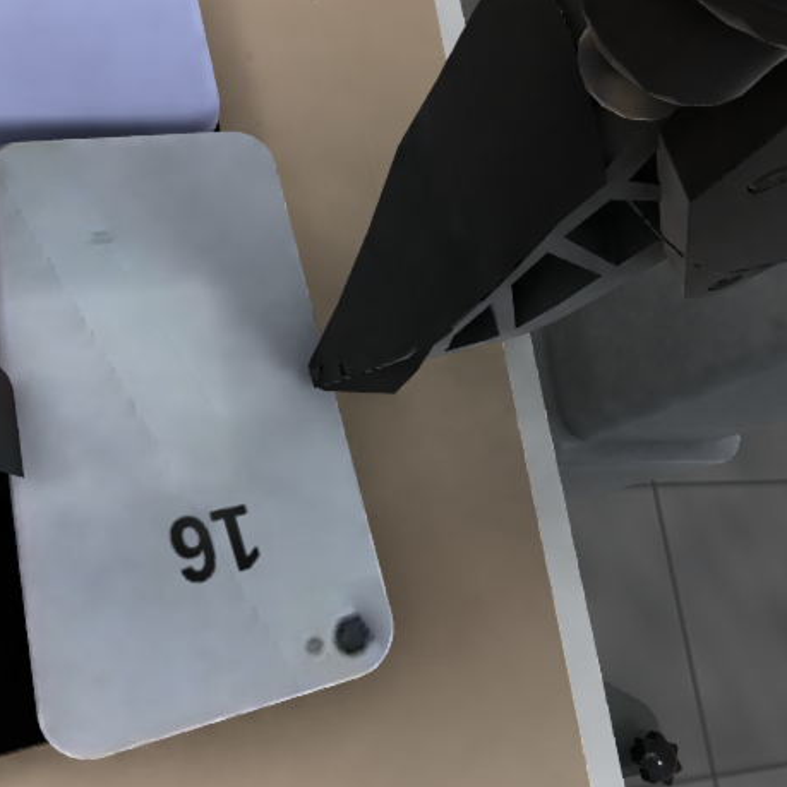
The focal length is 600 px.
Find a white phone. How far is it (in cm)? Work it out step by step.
Position in the image: (232, 539)
Edge pixels: (150, 135), (221, 720)
Size in pixels = √((221 - 150)² + (720 - 135)²) = 589 px
True size ≈ 11.1 cm
Depth = focal length × true size / size in pixels = 600 × 11.1 / 589 = 11.3 cm
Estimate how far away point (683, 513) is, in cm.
104.7
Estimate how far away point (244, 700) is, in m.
0.10
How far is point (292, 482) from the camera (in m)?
0.11
